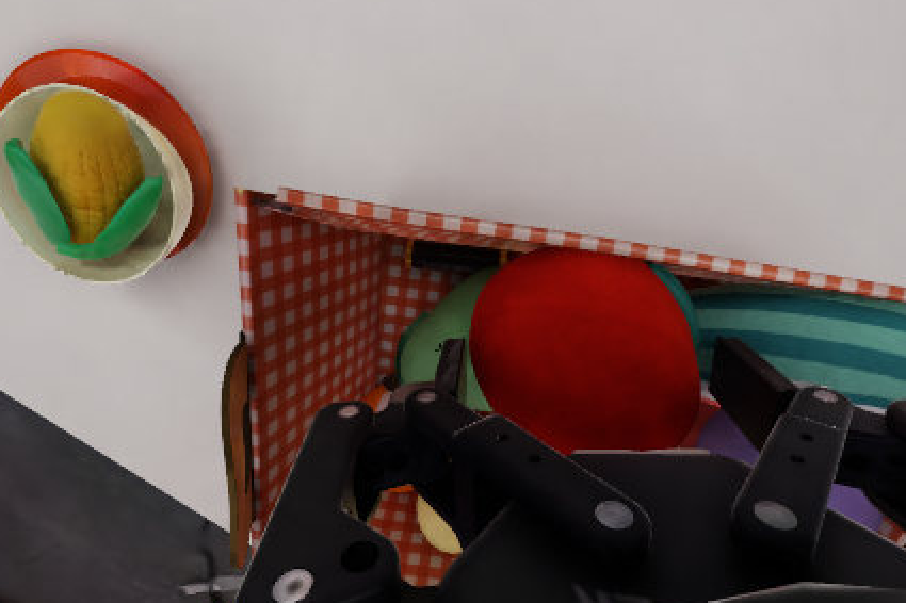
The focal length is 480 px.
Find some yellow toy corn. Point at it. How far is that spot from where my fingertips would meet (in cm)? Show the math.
Where the fingertips would meet: pixel (582, 346), depth ~ 17.7 cm
Yellow toy corn: pixel (77, 203), depth ~ 19.0 cm
Ahead = object depth - fingertip depth = 19.0 - 17.7 = 1.3 cm
Right of the fingertips ~ -19.8 cm
Down from the fingertips ~ -5.6 cm
Distance = sqrt(ahead**2 + right**2 + down**2) = sqrt(1.3**2 + (-19.8)**2 + (-5.6)**2) = 20.6 cm
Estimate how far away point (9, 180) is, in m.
0.209
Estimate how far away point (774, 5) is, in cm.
20.9
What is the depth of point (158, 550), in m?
1.342
